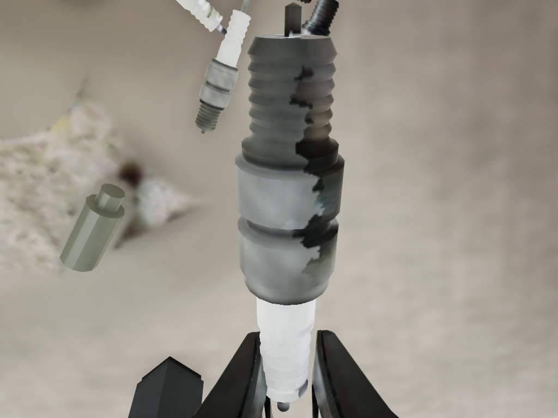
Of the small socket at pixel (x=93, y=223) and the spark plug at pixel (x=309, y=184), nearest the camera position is the spark plug.
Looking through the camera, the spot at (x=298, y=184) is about 5.7 cm away.
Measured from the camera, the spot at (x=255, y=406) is 6.8 cm away.
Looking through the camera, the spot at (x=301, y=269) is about 6.4 cm away.
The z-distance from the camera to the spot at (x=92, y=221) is 25.1 cm.
